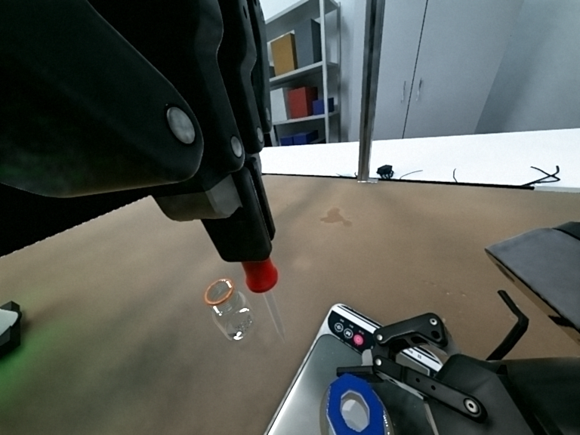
How far back from the lens is the clear glass bottle at (227, 301)?
a: 48.7 cm
b: 11.9 cm
c: 24.1 cm
d: 5.9 cm
c

i need the depth for the spot at (314, 423)
a: 17.5 cm
b: 3.7 cm
c: 10.4 cm
d: 6.2 cm
a

Given the spot at (356, 119) and the spot at (530, 253), return the one closer to the camera.
a: the spot at (530, 253)
b: the spot at (356, 119)
a

How far is the dropper at (259, 279) from the clear glass bottle at (227, 301)?
a: 36.4 cm
b: 19.9 cm
c: 66.6 cm
d: 121.8 cm
b

Which of the spot at (328, 282) and the dropper at (259, 279) is at the greater distance from the camera?
a: the dropper at (259, 279)
b: the spot at (328, 282)
b

Please identify which of the spot at (293, 149) and the spot at (470, 202) is nearest the camera.
a: the spot at (293, 149)
b: the spot at (470, 202)
b

the depth at the spot at (5, 24) (centimeters)?
1.1 cm

